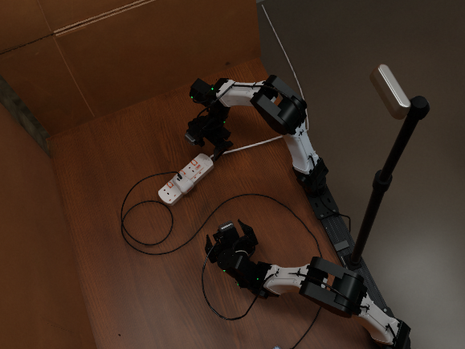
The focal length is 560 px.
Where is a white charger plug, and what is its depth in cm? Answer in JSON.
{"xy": [186, 186], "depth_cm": 175.4}
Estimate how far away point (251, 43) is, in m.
1.915
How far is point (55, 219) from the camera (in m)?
1.725
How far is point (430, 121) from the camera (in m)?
2.621
